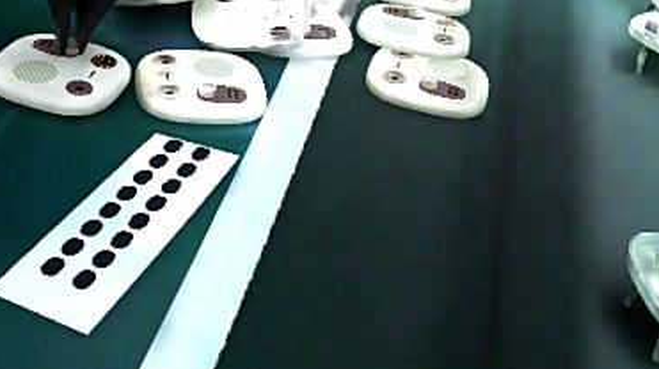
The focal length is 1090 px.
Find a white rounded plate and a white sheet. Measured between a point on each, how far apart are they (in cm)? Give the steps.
White rounded plate: pixel (246, 23), depth ≈ 98.1 cm
White sheet: pixel (109, 236), depth ≈ 71.3 cm
Difference across the image ≈ 17.2 cm
Depth difference = 98.1 − 71.3 = 26.8 cm
Distance = √(difference across the image² + depth difference²) = √(17.2² + 26.8²) = 31.8 cm
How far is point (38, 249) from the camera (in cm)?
69.5
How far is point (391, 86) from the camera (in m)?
0.93
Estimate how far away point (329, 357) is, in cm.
65.2
